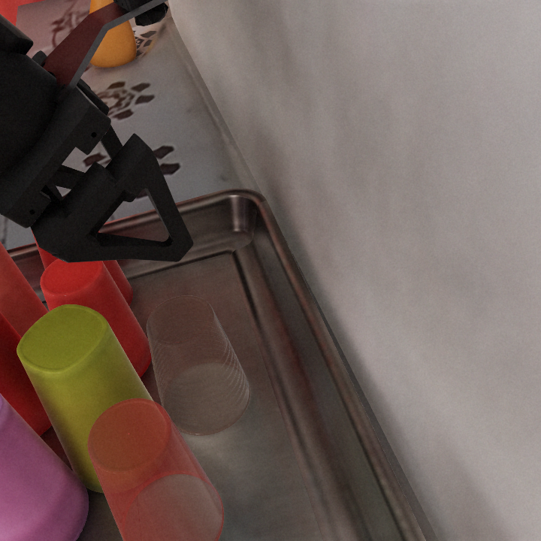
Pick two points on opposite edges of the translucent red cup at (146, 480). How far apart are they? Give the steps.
Physical span ~ 5.9 cm
Edge pixels: (106, 497), (196, 459)
Span in the image = sqrt((196 - 106)**2 + (497 - 459)**2) = 98 px
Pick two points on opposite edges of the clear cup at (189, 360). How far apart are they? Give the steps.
Physical span ~ 10.8 cm
Edge pixels: (162, 302), (222, 430)
Span in the image = sqrt((222 - 162)**2 + (430 - 302)**2) = 141 px
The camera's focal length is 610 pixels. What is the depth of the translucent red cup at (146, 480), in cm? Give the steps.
Depth = focal length * physical span / span in the image = 610 * 5.9 / 98 = 36.7 cm
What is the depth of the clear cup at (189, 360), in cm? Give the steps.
Depth = focal length * physical span / span in the image = 610 * 10.8 / 141 = 46.7 cm
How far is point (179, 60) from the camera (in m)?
1.026
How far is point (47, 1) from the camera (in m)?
1.467
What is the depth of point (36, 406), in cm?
48.9
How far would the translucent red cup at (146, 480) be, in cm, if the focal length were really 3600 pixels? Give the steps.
Depth = focal length * physical span / span in the image = 3600 * 5.9 / 98 = 216.7 cm
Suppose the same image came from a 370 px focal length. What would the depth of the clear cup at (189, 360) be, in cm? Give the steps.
Depth = focal length * physical span / span in the image = 370 * 10.8 / 141 = 28.3 cm
